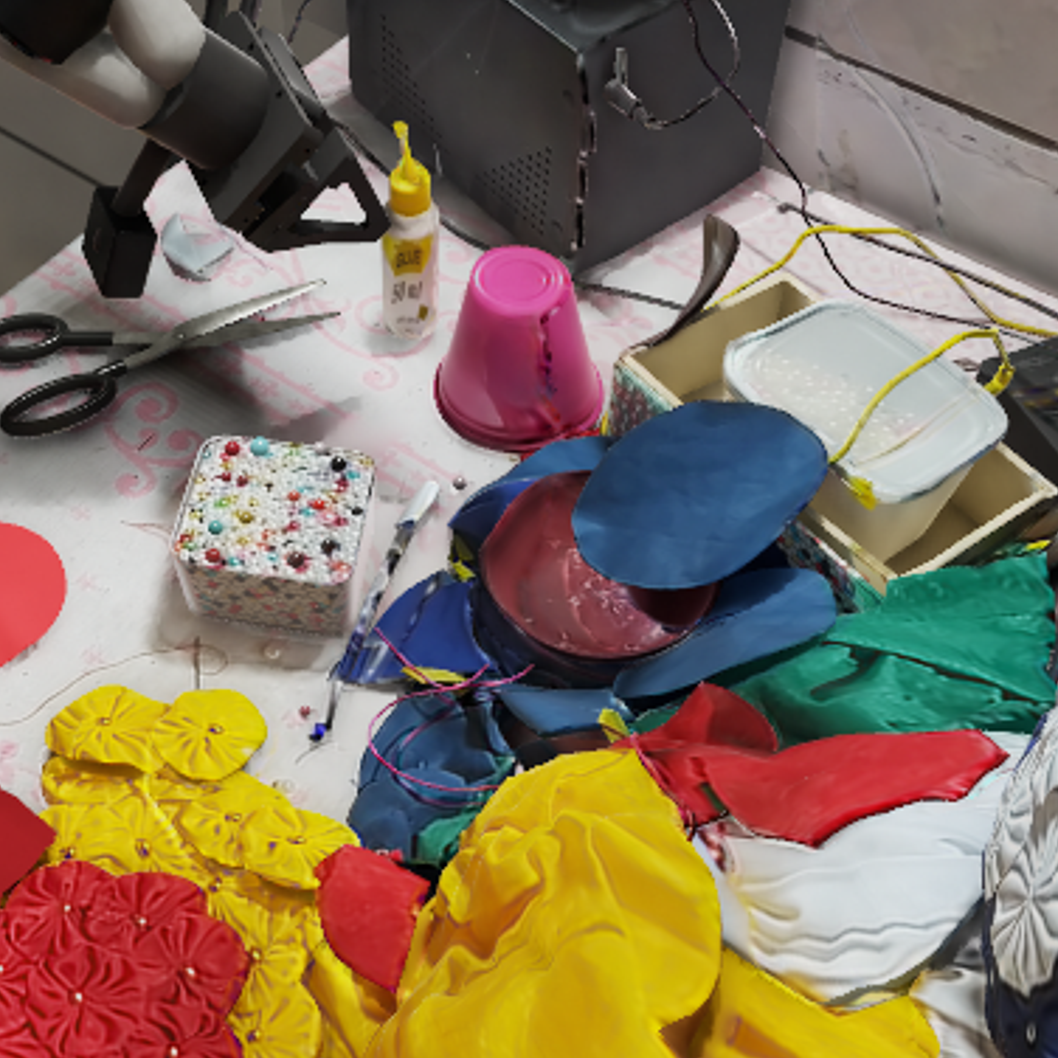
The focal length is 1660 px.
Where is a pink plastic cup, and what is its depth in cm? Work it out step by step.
Location: (510, 355)
Endpoints: (478, 258), (536, 450)
Span in pixels = √((536 - 478)² + (450 - 258)²) = 201 px
Actual span ≈ 10.8 cm
Depth = focal length × actual span / span in pixels = 1660 × 10.8 / 201 = 89.2 cm
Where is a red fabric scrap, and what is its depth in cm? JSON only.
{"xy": [783, 783], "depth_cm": 67.5}
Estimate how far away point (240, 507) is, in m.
0.830
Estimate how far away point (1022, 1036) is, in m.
0.516
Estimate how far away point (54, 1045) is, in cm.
71.0
